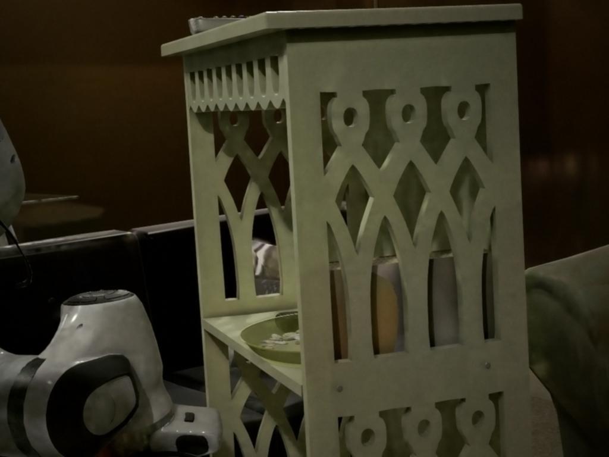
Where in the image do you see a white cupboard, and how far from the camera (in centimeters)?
(445, 103), 102.6 centimeters

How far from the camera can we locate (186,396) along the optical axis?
97.80 inches

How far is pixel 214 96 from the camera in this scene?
121.1 cm

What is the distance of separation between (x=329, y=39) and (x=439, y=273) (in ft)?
0.813

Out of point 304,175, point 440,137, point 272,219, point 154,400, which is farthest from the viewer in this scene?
point 272,219

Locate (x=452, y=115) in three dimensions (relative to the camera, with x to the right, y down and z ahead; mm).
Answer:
(139, -106, 1026)

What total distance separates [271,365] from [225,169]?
337 millimetres

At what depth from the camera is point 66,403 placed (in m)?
0.951

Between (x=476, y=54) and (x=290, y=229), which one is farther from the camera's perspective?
(x=290, y=229)

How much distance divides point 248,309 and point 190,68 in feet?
1.015

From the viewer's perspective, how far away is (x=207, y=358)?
1.363 m

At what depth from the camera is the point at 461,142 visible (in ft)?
3.383

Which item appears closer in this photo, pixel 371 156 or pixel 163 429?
pixel 163 429

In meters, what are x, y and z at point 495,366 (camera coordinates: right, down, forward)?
(0.186, 0.135, 1.064)

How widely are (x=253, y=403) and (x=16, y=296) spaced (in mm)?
618

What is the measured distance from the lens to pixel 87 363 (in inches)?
38.67

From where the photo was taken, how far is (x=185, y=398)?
8.092 feet

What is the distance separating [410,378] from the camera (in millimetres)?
1034
